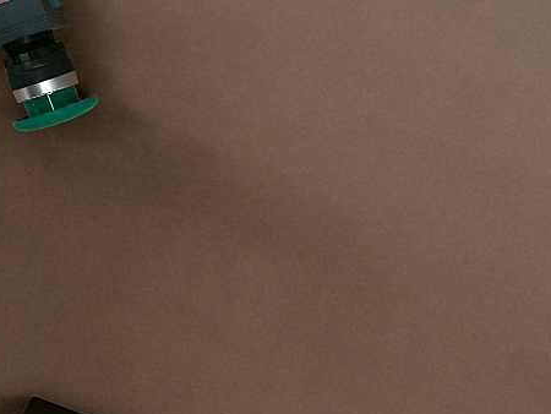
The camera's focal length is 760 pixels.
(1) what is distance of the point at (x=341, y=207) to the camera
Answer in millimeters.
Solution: 374
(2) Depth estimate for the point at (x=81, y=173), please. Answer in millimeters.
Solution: 365
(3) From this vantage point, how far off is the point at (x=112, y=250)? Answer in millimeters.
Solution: 378
